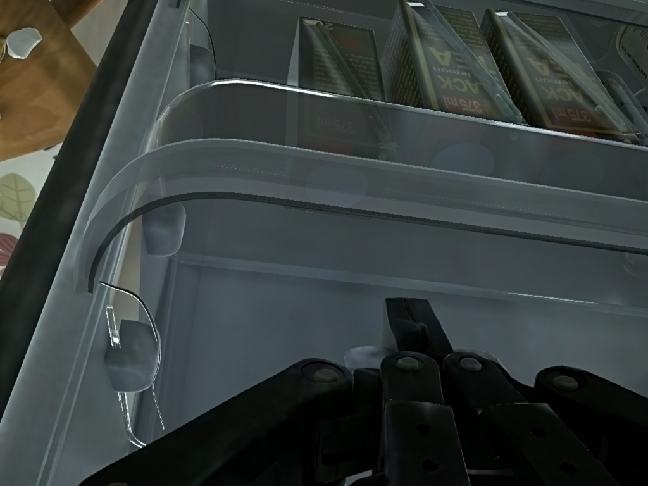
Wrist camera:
**Taking the spot at (481, 404) as the closer one, how much farther is the spot at (48, 178)?
[a] 1.8 cm
[b] 7.0 cm
[c] 14.1 cm
[d] 3.5 cm**
c

**Give the 3D distance separating the spot at (48, 178) and the spot at (257, 432).
[a] 50.7 cm
[b] 81.5 cm
[c] 19.6 cm
[d] 31.5 cm**
c

**Is the spot at (257, 432) more than 20 cm from where the picture was taken?
[a] Yes
[b] No**
b

**i need the depth for the spot at (565, 434)
[a] 9.6 cm
[b] 35.2 cm
[c] 18.4 cm**
a

